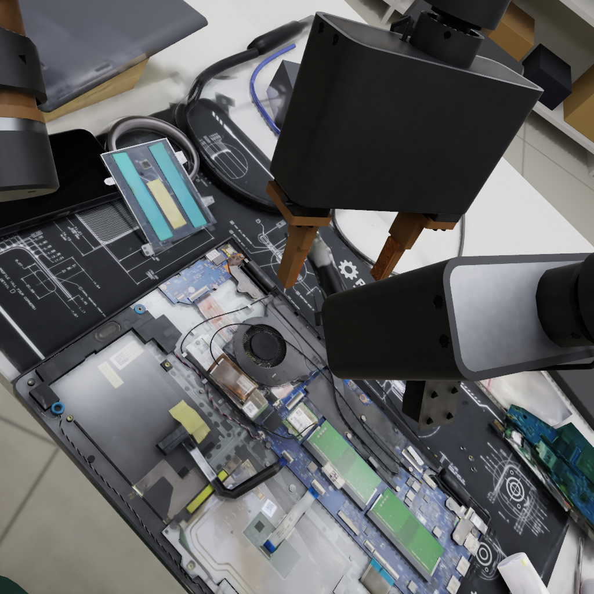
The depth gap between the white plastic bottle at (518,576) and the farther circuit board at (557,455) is 10.4cm.
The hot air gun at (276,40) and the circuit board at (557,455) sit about 61.0cm from each other.
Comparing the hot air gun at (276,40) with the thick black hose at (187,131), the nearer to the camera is the thick black hose.
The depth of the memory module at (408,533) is 45.6cm.
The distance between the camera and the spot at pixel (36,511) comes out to 108.0cm.
